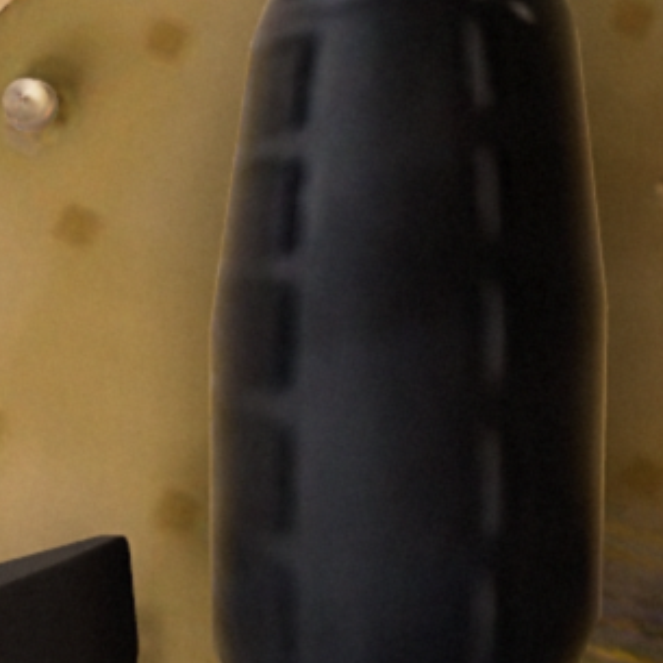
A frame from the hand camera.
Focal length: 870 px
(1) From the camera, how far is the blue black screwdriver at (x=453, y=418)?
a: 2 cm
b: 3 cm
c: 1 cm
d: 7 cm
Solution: d
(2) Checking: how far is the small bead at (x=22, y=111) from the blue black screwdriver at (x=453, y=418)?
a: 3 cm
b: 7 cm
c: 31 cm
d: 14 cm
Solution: b
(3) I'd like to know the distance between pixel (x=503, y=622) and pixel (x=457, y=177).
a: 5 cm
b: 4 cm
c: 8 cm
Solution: b
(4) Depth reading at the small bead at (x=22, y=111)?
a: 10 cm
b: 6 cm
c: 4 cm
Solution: a
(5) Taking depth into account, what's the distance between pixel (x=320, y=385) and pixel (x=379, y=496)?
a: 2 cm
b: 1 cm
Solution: b
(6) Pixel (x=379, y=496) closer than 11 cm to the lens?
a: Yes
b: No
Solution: a
